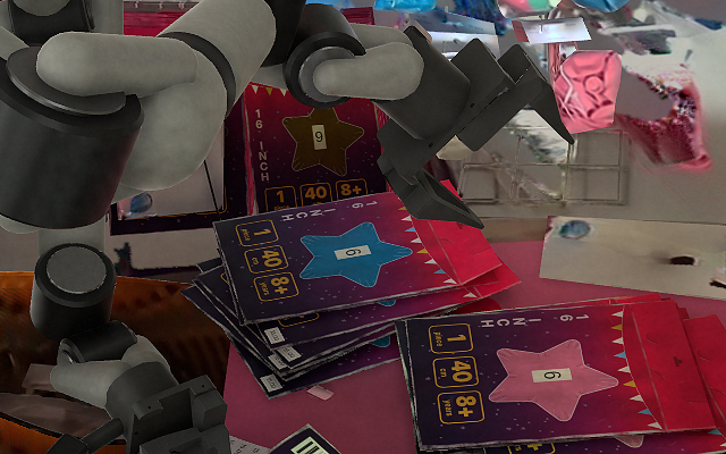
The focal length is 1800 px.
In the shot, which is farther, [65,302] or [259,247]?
[259,247]

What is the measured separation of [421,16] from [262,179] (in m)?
0.259

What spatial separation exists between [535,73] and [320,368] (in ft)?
1.312

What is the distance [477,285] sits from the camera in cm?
159.4

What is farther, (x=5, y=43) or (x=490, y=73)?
(x=490, y=73)

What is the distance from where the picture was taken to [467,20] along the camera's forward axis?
1965 mm

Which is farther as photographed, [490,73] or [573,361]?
[573,361]

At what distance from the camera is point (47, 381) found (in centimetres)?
213.2

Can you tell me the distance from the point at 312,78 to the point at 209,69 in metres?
0.192

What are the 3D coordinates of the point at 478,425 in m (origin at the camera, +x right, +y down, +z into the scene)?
(0.091, 0.157, 1.427)

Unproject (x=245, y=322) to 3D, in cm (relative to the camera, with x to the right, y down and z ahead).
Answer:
(-10.2, 8.3, 155.9)

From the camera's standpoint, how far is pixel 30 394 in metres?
2.202

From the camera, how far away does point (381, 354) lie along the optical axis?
1.548m

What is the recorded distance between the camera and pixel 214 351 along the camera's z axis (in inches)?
84.90

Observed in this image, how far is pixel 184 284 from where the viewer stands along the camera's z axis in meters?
2.102

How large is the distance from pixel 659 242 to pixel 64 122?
88.8 centimetres

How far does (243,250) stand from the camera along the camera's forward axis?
1.655 metres
